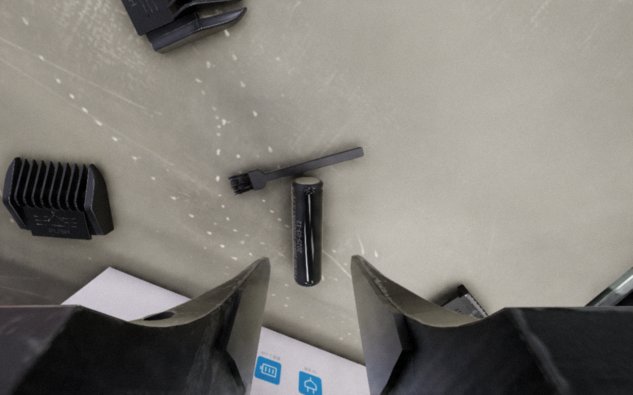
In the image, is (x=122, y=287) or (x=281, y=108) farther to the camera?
(x=122, y=287)

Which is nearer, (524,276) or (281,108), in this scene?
(281,108)

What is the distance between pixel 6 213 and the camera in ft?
0.532

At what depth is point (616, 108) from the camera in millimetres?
148

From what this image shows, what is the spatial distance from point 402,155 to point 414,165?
0.010 m

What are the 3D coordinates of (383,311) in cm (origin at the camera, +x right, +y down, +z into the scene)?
(2.0, 3.5, 8.0)

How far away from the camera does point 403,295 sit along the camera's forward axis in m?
0.085

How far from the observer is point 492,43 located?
0.447 ft

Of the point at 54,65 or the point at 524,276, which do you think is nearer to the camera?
the point at 54,65

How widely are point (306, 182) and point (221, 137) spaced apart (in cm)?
5.5

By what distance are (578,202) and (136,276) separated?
11.54 inches

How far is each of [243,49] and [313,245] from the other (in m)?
0.111

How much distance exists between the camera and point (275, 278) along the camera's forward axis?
182mm

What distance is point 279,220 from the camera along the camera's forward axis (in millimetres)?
167

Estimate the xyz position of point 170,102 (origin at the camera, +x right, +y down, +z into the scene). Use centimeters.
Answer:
(-7.9, -5.1, 14.3)

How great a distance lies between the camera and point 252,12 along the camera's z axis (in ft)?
0.425

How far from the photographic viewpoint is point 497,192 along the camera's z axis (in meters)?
0.164
